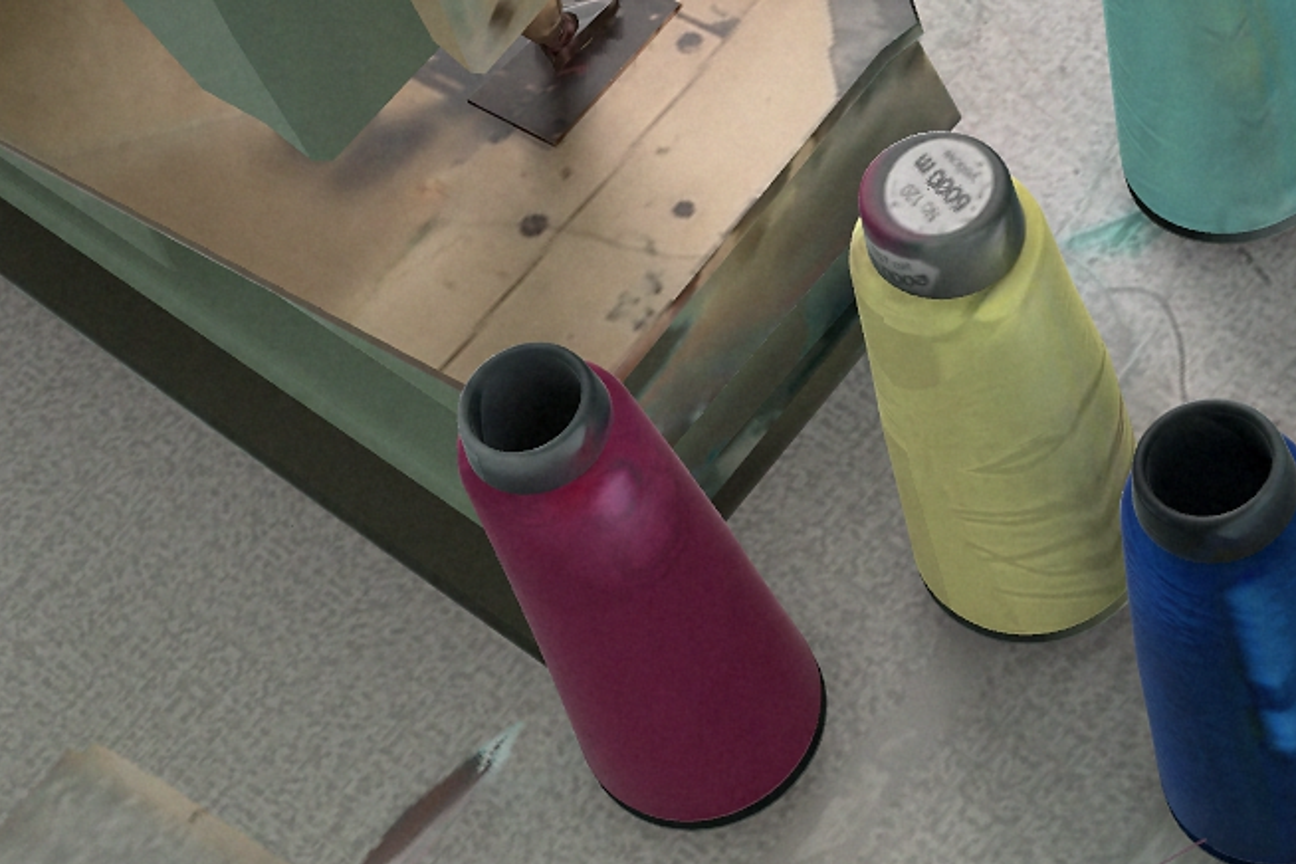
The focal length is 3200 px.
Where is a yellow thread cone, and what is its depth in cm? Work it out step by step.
Position in the image: (995, 555)
Opposite edges: (880, 414), (1109, 357)
Apparent size = √((1109 − 880)² + (414 − 357)²) = 236 px
True size ≈ 6.1 cm
Distance from the camera = focal length × true size / apparent size = 3200 × 6.1 / 236 = 82.7 cm
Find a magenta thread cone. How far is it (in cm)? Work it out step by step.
Position in the image: (629, 605)
Opposite edges: (537, 643), (723, 519)
Apparent size = √((723 − 537)² + (643 − 519)²) = 224 px
True size ≈ 5.8 cm
Distance from the camera = focal length × true size / apparent size = 3200 × 5.8 / 224 = 82.9 cm
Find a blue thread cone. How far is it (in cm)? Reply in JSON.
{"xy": [1251, 779], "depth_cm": 79.4}
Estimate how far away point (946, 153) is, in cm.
77.0
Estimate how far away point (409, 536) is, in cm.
95.1
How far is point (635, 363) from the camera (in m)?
0.865
